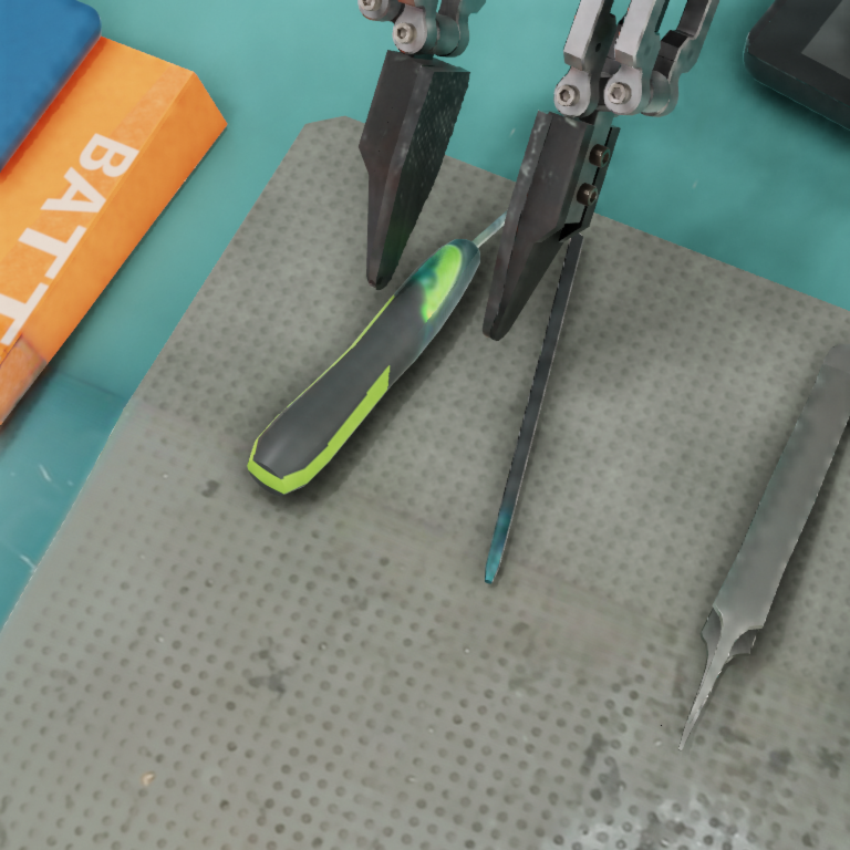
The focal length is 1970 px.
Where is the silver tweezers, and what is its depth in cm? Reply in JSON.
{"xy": [781, 497], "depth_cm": 50.0}
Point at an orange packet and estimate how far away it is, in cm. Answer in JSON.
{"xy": [52, 196], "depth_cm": 52.4}
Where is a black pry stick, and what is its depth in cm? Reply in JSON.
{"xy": [568, 268], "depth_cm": 54.0}
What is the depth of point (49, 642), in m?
0.48
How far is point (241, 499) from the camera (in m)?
0.50
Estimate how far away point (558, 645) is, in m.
0.48
